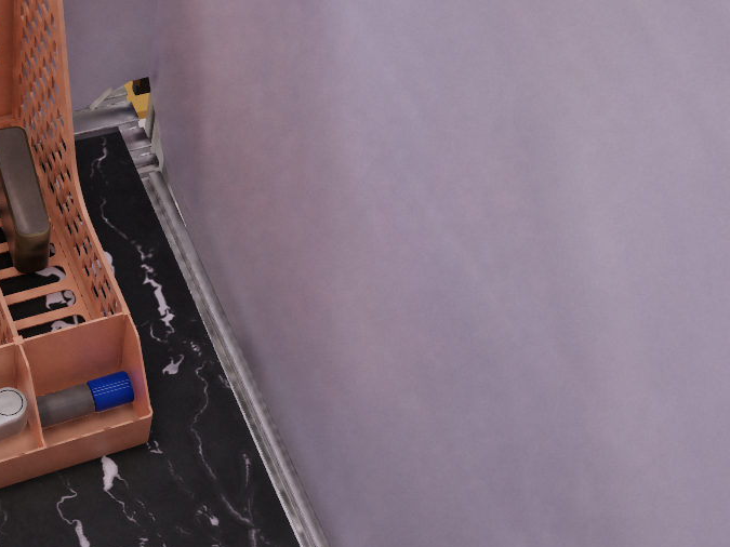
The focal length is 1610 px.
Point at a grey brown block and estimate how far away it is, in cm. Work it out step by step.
Pixel: (27, 195)
Opposite edges: (0, 128), (38, 271)
Span in pixels = sqrt((38 - 0)^2 + (271 - 128)^2) = 148 px
Physical span: about 11.8 cm
Distance from the camera = focal length * physical span / span in pixels = 1610 * 11.8 / 148 = 128.4 cm
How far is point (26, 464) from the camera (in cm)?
114.5
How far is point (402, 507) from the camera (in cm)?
103.8
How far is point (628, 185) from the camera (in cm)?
67.2
